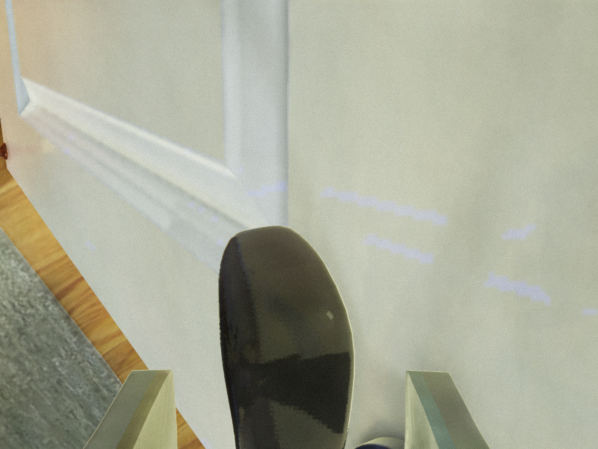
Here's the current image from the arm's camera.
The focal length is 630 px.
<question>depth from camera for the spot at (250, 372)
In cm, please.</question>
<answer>Roughly 10.1 cm.</answer>
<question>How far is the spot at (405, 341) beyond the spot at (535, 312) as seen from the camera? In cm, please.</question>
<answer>Roughly 3.6 cm.</answer>
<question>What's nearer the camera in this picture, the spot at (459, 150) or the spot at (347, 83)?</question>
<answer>The spot at (459, 150).</answer>
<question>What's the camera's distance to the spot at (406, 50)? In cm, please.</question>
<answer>Roughly 14.4 cm.</answer>
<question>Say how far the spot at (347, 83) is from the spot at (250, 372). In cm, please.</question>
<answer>Roughly 9.0 cm.</answer>
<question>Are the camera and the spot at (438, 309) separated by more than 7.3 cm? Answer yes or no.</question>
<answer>Yes.</answer>
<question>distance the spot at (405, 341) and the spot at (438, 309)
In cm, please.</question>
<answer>Roughly 1.7 cm.</answer>
